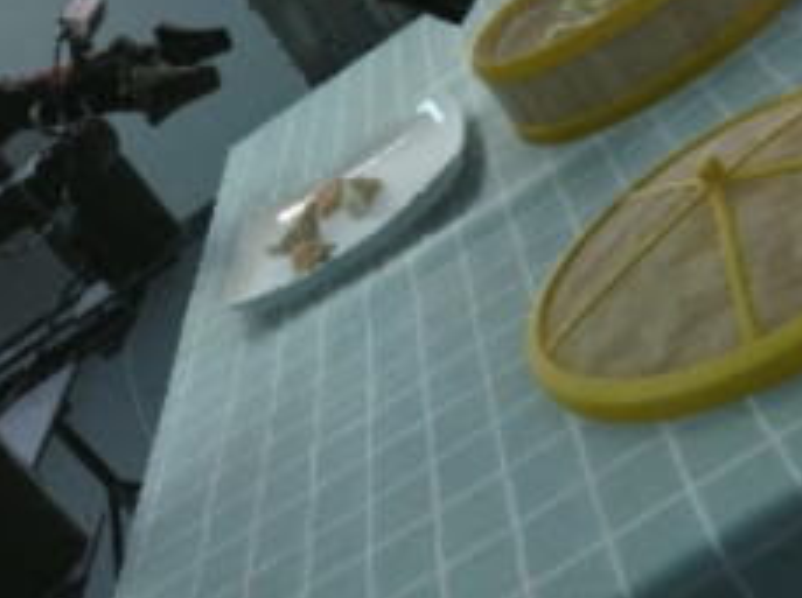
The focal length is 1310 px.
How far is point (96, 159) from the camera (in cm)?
126.3
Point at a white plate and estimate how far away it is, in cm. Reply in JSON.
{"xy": [425, 169], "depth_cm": 107.9}
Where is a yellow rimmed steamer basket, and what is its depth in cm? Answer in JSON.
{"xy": [548, 78], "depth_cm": 92.5}
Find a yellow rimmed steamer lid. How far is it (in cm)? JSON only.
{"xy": [800, 183], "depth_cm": 61.5}
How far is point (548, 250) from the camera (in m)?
0.812
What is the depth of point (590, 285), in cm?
67.9
